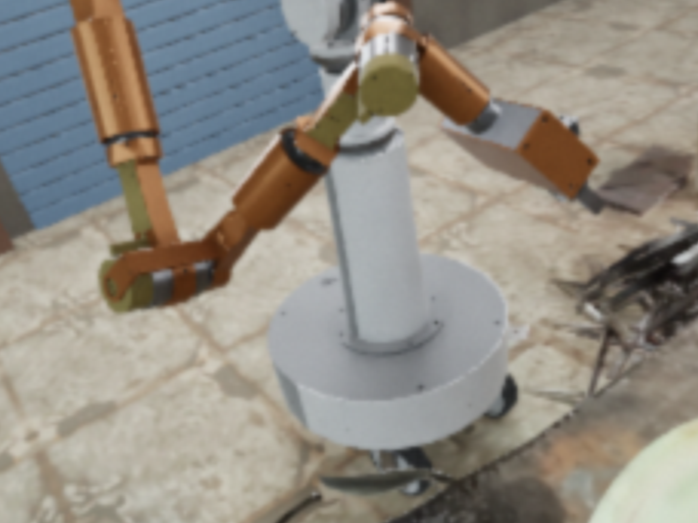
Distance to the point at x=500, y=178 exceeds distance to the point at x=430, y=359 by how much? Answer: 1.34 meters
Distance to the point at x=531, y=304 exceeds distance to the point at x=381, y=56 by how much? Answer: 1.46 meters
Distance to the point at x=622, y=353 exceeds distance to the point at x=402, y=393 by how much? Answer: 0.47 meters
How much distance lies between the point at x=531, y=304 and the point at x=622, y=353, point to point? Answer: 0.32 meters
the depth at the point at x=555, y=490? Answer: 0.61 meters
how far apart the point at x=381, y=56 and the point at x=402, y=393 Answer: 0.86 meters
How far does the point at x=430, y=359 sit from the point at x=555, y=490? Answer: 0.76 meters
